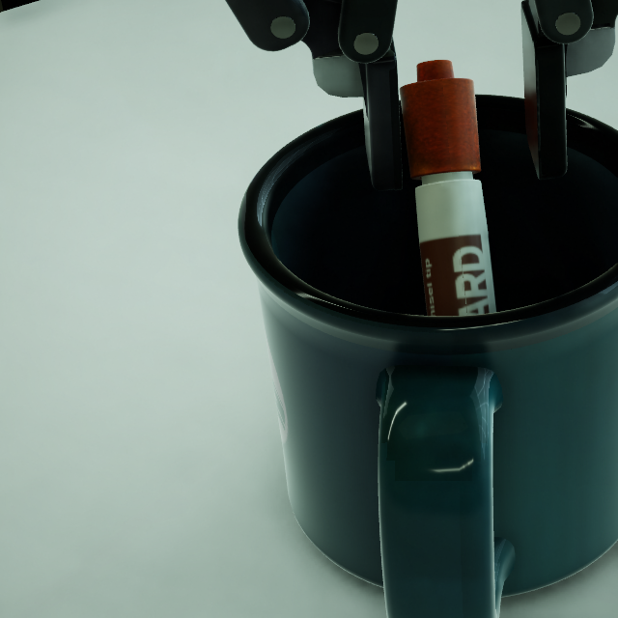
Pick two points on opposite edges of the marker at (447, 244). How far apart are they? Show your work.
Actual size ≈ 1.7 cm
Edge pixels: (420, 248), (488, 240)
Size in pixels = √((488 − 420)² + (248 − 240)²) = 68 px
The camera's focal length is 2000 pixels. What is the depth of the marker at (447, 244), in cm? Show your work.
Distance from the camera = focal length × actual size / size in pixels = 2000 × 1.7 / 68 = 50.0 cm
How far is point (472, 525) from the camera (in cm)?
44.0
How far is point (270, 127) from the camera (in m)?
0.701
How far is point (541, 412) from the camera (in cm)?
46.8
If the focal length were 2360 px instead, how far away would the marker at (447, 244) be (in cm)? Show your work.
Distance from the camera = focal length × actual size / size in pixels = 2360 × 1.7 / 68 = 59.0 cm
